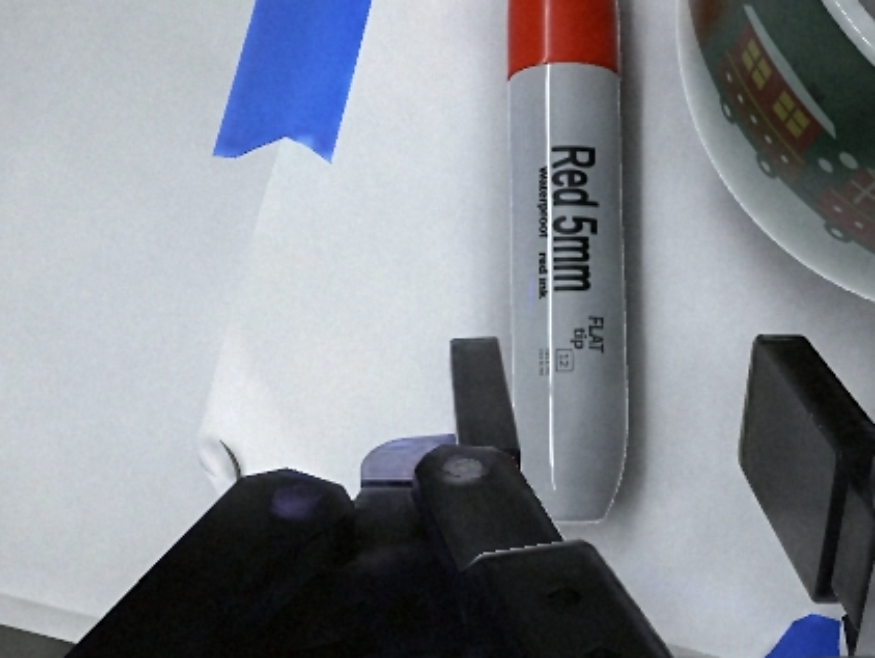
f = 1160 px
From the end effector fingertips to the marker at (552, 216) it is 6 centimeters.
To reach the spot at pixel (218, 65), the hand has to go left.
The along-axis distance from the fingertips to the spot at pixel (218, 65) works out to 9 centimeters.
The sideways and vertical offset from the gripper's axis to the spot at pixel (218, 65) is 7 centimeters left and 3 centimeters up.
